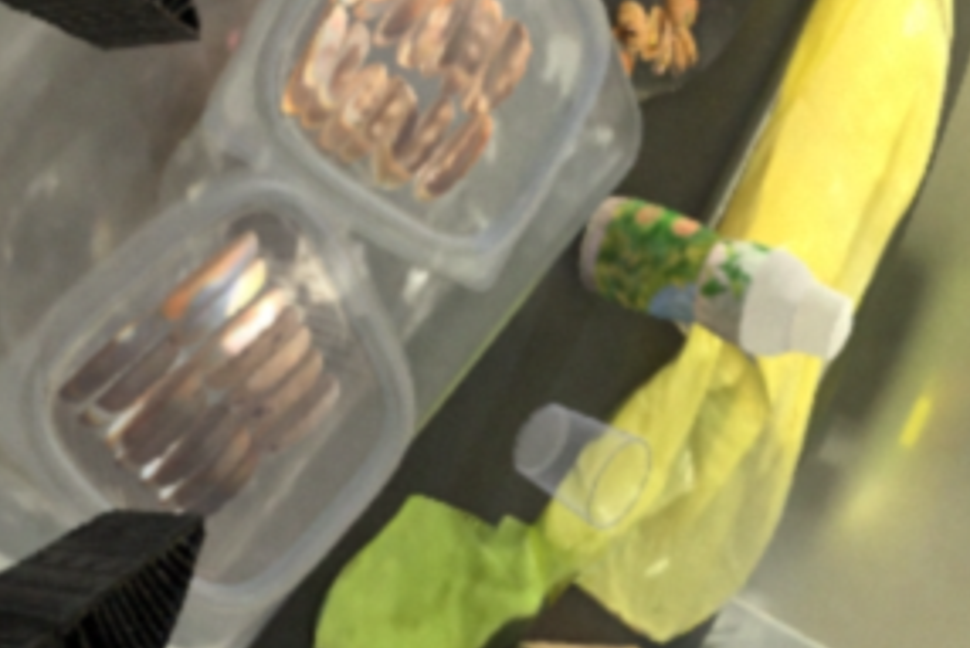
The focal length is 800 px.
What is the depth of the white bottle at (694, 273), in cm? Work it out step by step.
Actual size: about 6.7 cm
Endpoints: (678, 322), (710, 230)
Apparent size = sqrt((710 - 678)^2 + (322 - 230)^2) = 97 px
Depth = focal length * actual size / apparent size = 800 * 6.7 / 97 = 55.3 cm
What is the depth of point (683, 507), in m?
0.86
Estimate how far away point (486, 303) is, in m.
0.37
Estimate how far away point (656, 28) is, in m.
0.52
